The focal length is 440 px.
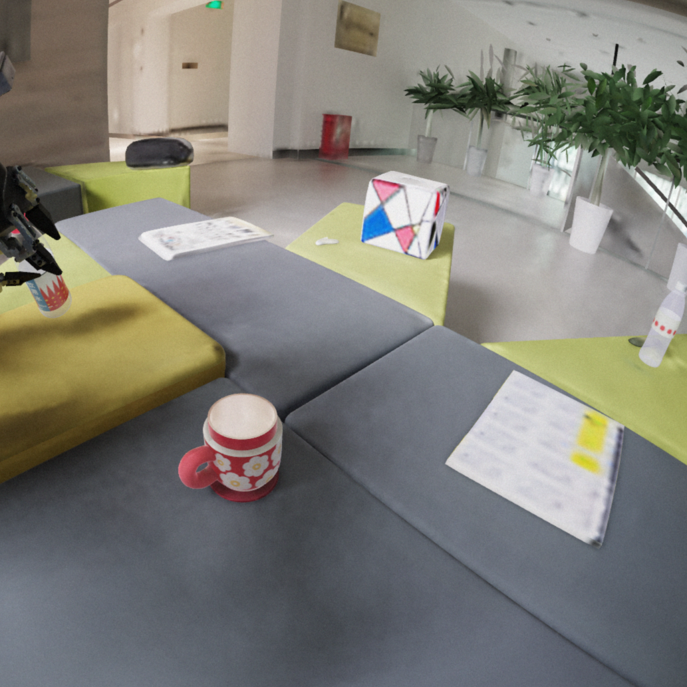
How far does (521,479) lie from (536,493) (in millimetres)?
30

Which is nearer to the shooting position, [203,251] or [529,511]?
[529,511]

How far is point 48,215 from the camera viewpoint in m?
0.41

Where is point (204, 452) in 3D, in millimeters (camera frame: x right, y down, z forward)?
(-149, 117, 444)

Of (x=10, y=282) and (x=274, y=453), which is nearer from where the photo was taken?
(x=274, y=453)

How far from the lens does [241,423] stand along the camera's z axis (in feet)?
1.75

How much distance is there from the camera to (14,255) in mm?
347

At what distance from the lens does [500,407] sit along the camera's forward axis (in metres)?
0.68

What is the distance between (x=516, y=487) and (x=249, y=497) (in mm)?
349

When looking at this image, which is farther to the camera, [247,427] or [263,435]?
[247,427]

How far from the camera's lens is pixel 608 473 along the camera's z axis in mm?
569

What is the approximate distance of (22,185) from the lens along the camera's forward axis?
0.35m

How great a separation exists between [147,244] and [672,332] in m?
1.40

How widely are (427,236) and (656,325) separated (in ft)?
2.16

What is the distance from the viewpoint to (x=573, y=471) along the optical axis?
568 mm

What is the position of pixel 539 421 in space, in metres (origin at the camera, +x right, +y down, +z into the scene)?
(0.322, 0.123, 0.659)

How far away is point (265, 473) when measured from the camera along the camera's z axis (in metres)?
0.47
